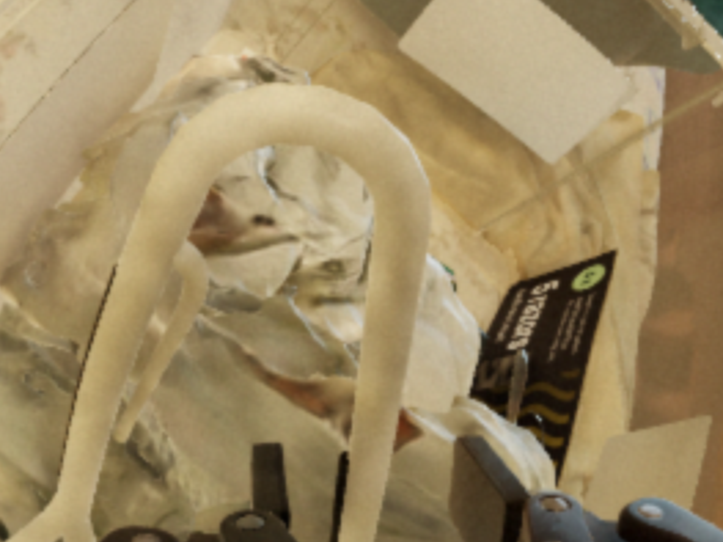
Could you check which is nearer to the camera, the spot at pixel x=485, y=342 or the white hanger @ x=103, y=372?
The white hanger @ x=103, y=372.
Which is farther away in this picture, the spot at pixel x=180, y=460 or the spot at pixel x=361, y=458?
The spot at pixel x=180, y=460.
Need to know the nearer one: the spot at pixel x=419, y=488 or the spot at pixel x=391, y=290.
The spot at pixel x=391, y=290.
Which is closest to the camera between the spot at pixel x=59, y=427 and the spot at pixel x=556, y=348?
The spot at pixel x=59, y=427.
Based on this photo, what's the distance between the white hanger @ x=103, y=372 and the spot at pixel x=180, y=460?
13.2 cm.
